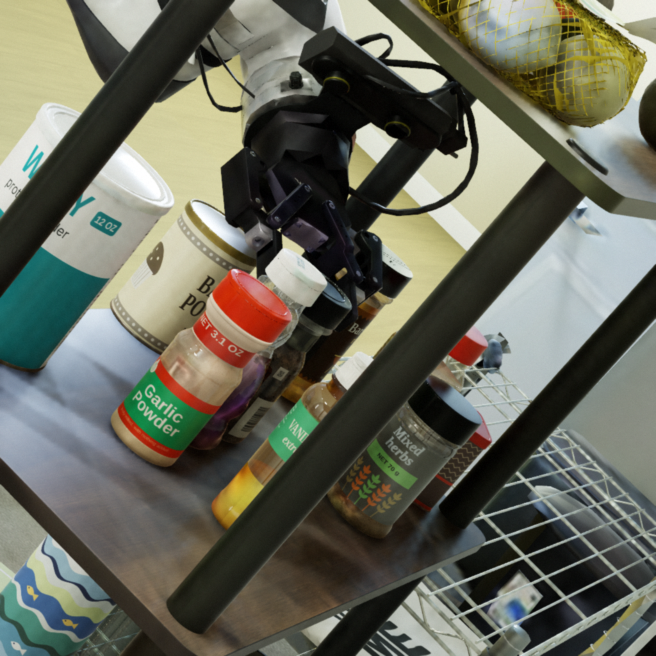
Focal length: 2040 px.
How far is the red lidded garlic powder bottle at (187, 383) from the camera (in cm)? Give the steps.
True size ~ 10.9 cm
Opposite edges: (133, 451), (236, 324)
Size in the image = sqrt((236 - 133)**2 + (451 - 324)**2) = 164 px
Depth = focal length * true size / size in the image = 2040 * 10.9 / 164 = 135.6 cm
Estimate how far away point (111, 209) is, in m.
1.260
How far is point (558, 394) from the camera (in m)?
1.633
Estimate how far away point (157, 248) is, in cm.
151.1
